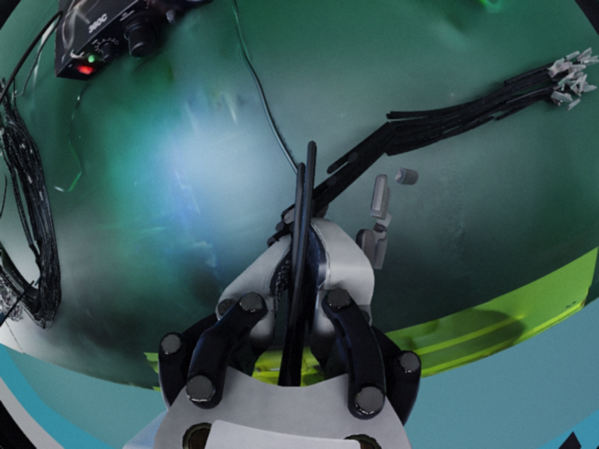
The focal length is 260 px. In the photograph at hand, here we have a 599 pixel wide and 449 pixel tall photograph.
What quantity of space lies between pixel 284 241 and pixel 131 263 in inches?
10.79

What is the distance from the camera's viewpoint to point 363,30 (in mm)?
178

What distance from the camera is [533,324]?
21.5cm

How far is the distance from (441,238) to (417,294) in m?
0.059

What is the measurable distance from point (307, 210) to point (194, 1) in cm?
25.6

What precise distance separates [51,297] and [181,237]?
0.416m

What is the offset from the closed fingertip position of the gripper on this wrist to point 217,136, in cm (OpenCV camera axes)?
(-7.5, -8.7, 9.2)

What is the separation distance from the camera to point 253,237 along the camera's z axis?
246 millimetres

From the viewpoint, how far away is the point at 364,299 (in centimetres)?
9.1

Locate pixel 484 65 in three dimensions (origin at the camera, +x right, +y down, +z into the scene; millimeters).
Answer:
(169, -145, 166)

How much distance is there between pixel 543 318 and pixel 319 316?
335 millimetres

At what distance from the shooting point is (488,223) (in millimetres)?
202

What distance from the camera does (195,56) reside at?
0.205m

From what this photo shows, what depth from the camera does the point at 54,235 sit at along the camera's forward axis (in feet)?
1.018

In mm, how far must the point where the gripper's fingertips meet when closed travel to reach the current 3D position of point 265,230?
113

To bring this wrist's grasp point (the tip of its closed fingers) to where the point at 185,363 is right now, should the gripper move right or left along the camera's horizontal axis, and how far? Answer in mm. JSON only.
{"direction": "left", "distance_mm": 37}

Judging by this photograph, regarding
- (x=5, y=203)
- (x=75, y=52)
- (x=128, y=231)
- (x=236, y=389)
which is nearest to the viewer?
(x=236, y=389)

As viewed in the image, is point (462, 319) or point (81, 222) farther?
point (81, 222)

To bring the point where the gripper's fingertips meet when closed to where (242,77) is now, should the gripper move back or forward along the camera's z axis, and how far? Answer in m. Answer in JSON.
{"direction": "forward", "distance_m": 0.073}

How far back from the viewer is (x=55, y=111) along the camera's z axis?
250 mm

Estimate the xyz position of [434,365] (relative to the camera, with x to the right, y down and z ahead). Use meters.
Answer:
(0.159, 0.167, 0.250)

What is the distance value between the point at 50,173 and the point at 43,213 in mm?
79

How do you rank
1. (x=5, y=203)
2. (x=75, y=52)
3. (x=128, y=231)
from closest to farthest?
(x=75, y=52), (x=128, y=231), (x=5, y=203)

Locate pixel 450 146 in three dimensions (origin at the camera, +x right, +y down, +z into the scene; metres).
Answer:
(0.130, -0.068, 0.193)

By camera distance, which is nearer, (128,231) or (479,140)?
(479,140)

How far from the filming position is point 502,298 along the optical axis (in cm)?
21.6
